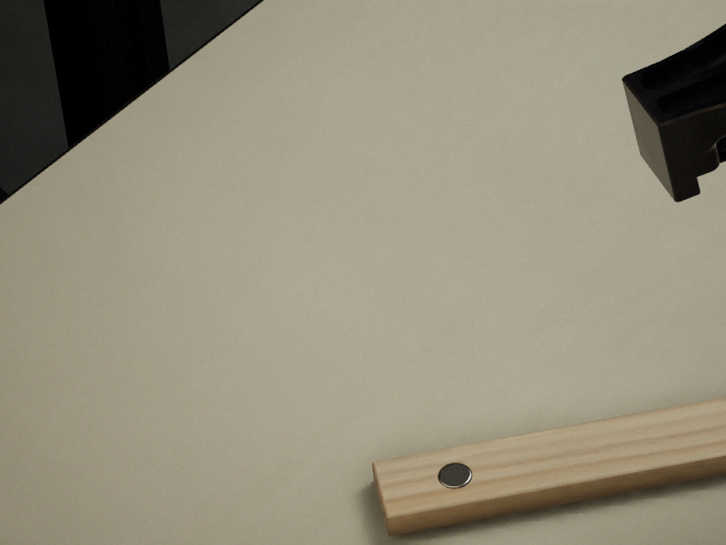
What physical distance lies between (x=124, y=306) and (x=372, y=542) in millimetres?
94

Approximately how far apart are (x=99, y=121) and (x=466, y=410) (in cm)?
55.4

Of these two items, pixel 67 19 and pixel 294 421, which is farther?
pixel 67 19

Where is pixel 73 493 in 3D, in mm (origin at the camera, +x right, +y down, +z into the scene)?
(-64, 48, 856)

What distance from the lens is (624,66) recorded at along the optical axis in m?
0.94

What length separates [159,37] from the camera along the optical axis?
1.39 m

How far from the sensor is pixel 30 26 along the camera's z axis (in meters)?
2.10

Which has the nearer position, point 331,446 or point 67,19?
point 331,446

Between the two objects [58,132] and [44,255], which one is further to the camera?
[58,132]

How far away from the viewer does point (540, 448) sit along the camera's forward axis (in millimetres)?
847

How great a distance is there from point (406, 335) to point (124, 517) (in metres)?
0.08

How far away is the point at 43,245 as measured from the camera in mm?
911

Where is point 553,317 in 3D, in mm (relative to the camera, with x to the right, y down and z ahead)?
(43, 10, 883)

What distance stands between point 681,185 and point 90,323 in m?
0.19

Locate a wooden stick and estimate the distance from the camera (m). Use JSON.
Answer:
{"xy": [562, 480], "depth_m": 0.840}

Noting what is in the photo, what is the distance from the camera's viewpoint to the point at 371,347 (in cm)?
88.1

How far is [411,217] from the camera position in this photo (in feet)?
2.98

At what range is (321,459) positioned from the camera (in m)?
0.86
